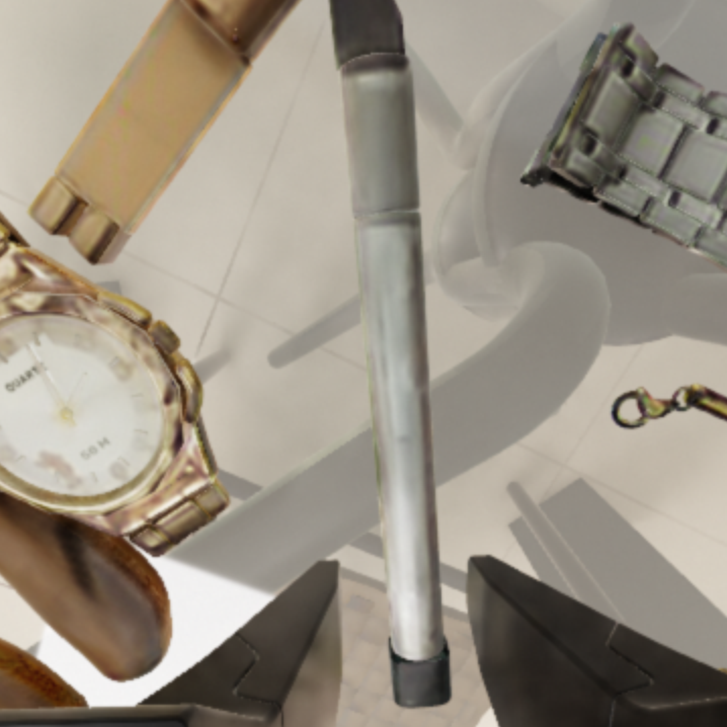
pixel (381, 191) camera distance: 0.113 meters
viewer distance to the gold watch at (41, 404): 0.112 meters
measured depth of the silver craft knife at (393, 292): 0.115 meters
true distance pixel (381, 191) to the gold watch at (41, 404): 0.073 meters
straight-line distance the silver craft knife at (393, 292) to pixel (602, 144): 0.042 meters
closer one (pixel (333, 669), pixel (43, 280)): pixel (333, 669)
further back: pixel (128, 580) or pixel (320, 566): pixel (128, 580)
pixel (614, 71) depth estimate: 0.111 meters
